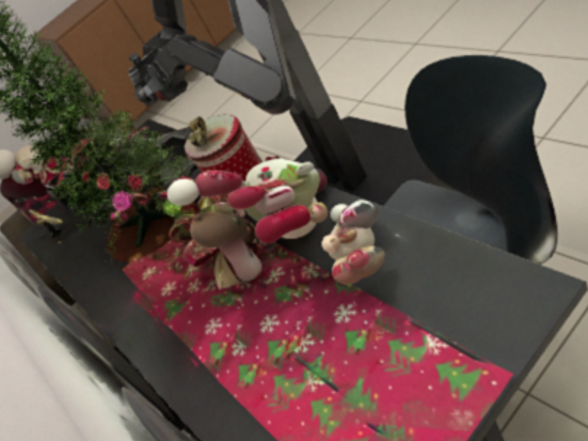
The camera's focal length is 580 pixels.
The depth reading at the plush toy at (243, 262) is 1.28 meters.
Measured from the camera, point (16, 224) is 2.42 meters away.
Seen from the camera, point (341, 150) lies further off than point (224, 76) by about 0.70 meters.
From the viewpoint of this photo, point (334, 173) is 2.19 meters away.
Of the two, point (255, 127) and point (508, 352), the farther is point (255, 127).
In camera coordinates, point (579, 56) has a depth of 2.52 meters.
